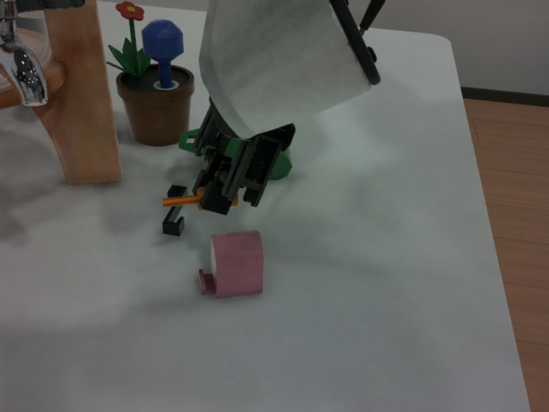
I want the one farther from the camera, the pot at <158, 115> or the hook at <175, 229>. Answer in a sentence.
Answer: Looking at the pot at <158, 115> and the hook at <175, 229>, the one further back is the pot.
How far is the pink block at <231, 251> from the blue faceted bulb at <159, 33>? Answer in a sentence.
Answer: Measured point to point, the pink block at <231, 251> and the blue faceted bulb at <159, 33> are 0.211 m apart.
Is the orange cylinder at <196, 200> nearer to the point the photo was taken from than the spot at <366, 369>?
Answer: No.
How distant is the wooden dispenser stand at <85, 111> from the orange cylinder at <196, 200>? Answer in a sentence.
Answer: A straight line from the orange cylinder at <196, 200> to the wooden dispenser stand at <85, 111> would be 0.115 m long.
